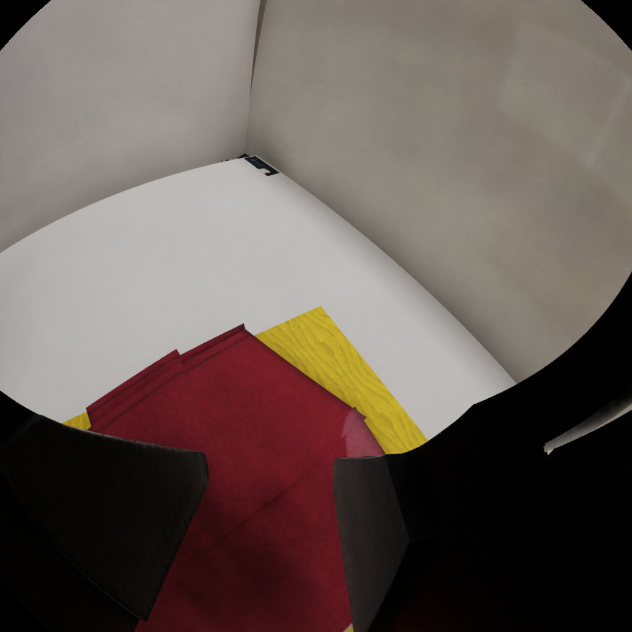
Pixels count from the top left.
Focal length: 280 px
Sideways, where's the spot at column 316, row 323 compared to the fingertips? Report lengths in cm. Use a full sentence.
The arm's lateral step to align the jaws with the spot at column 316, row 323 is 1.6 cm right.
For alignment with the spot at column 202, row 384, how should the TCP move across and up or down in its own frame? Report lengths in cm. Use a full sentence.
The sideways and vertical offset from the gripper's axis to the spot at column 202, row 384 is 4.8 cm left and 1.5 cm down.
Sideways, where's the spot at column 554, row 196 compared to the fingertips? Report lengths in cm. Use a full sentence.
The arm's lateral step to align the jaws with the spot at column 554, row 196 is 25.7 cm right.
